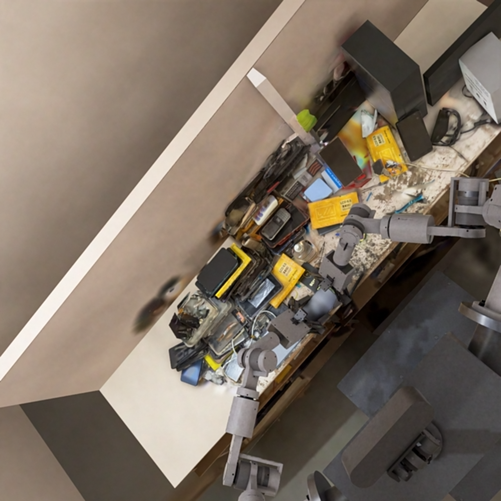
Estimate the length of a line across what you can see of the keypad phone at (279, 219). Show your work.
Actual size: about 11.0 cm
Endpoints: (265, 236), (287, 211)
Size in pixels = sqrt((287 - 265)^2 + (236 - 211)^2) = 33 px
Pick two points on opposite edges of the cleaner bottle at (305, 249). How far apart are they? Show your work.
Actual size: about 6.9 cm
Endpoints: (296, 259), (312, 243)
Size in pixels = sqrt((312 - 296)^2 + (259 - 243)^2) = 23 px
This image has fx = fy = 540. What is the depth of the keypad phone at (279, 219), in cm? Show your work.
Depth = focal length * actual size / size in pixels = 540 * 11.0 / 33 = 180.0 cm
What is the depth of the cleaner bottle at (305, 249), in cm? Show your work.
Depth = focal length * actual size / size in pixels = 540 * 6.9 / 23 = 162.0 cm
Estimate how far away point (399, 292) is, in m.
2.122
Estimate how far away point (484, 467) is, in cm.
178.2
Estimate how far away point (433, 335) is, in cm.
189.3
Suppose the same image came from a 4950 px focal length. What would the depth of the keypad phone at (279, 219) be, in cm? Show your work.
Depth = focal length * actual size / size in pixels = 4950 * 11.0 / 33 = 1650.0 cm
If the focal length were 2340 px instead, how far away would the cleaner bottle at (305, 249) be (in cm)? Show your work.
Depth = focal length * actual size / size in pixels = 2340 * 6.9 / 23 = 702.0 cm
